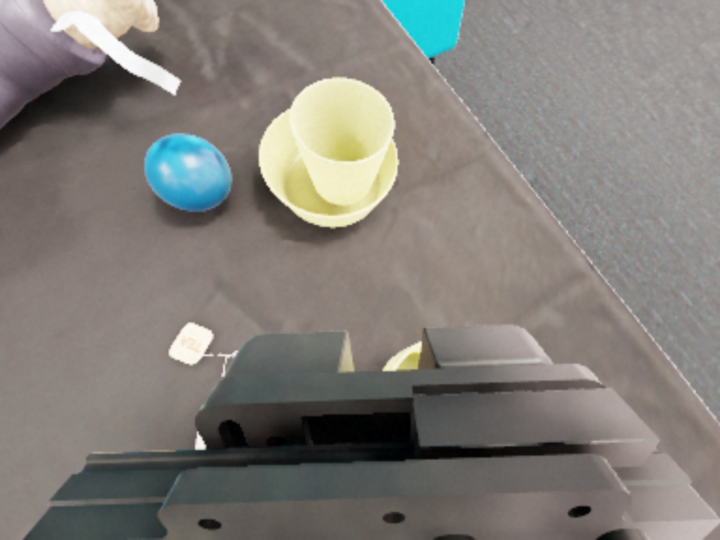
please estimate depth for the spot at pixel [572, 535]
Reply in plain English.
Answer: From the lens, the spot at pixel [572, 535] is about 3.1 cm away.
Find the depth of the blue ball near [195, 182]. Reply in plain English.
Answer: Along the camera's viewing axis, the blue ball near [195, 182] is 22.7 cm out.
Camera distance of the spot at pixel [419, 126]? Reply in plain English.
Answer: The z-distance from the camera to the spot at pixel [419, 126] is 31.8 cm.
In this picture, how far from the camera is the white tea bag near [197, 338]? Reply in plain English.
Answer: Looking through the camera, the white tea bag near [197, 338] is about 24.1 cm away.
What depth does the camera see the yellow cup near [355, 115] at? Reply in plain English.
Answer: The range from the camera to the yellow cup near [355, 115] is 24.1 cm.
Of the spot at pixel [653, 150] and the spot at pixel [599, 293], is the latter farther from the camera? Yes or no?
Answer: No
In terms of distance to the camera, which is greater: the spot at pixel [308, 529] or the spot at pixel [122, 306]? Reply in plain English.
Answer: In this photo, of the spot at pixel [308, 529] and the spot at pixel [122, 306], the more distant one is the spot at pixel [122, 306].
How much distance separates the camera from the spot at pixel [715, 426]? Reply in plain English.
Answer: Seen from the camera, the spot at pixel [715, 426] lies at a depth of 24.9 cm.
